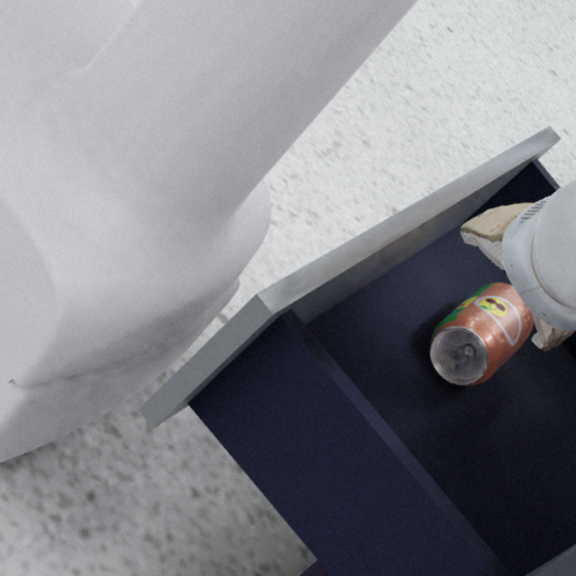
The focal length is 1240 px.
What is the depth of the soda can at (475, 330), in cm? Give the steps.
Actual span ≈ 6.5 cm
Edge pixels: (455, 309), (505, 361)
Apparent span = √((505 - 455)² + (361 - 309)²) = 72 px
Depth = focal length · actual span / apparent span = 1240 · 6.5 / 72 = 111.9 cm
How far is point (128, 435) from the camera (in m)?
1.334
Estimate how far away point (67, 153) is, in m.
1.051
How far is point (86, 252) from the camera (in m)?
1.043
